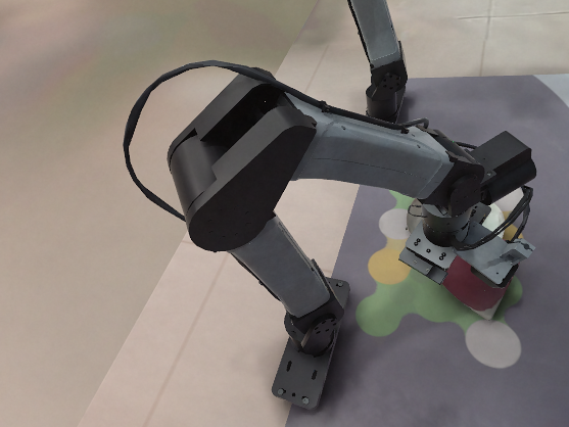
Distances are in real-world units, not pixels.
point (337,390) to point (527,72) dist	79.1 centimeters.
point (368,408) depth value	55.1 centimeters.
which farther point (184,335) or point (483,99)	Point (483,99).
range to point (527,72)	87.8 centimeters.
